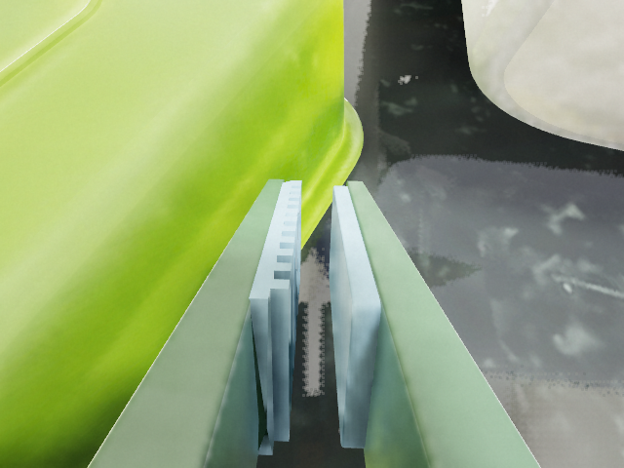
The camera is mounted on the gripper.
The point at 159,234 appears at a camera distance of 6.6 centimeters.
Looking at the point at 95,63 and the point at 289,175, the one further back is the point at 289,175.
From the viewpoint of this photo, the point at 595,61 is 6.7 centimeters away.
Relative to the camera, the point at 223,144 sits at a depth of 7.2 centimeters.
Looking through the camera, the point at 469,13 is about 8.5 centimeters away.
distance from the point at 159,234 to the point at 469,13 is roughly 8.4 centimeters
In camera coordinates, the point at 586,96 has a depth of 7.6 centimeters.
